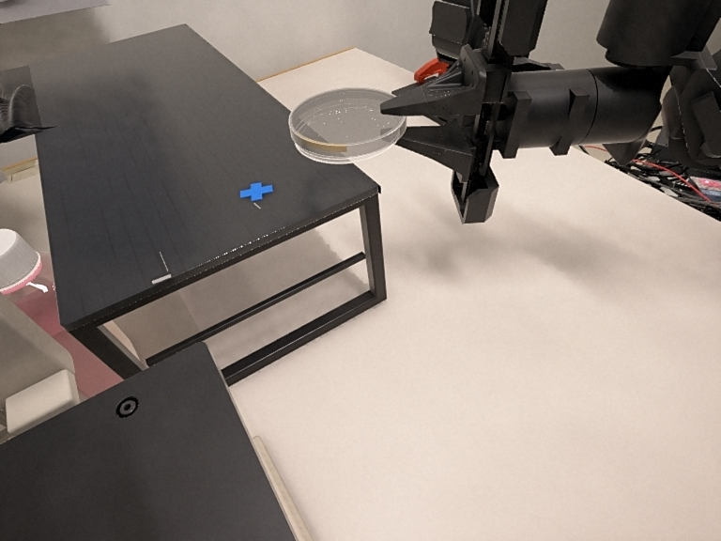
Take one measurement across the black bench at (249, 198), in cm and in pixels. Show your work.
Actual span ~ 26.2 cm
Edge pixels: (47, 226), (376, 182)
Span in the image = sqrt((376 - 47)**2 + (226 - 182)**2) = 332 px
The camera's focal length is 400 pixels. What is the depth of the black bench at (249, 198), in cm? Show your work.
Depth = focal length * actual span / span in the image = 400 * 26.2 / 332 = 31.6 cm
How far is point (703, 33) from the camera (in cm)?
26.5
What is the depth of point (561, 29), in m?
1.436
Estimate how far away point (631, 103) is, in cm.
29.5
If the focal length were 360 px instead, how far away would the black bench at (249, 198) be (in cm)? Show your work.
Depth = focal length * actual span / span in the image = 360 * 26.2 / 332 = 28.4 cm
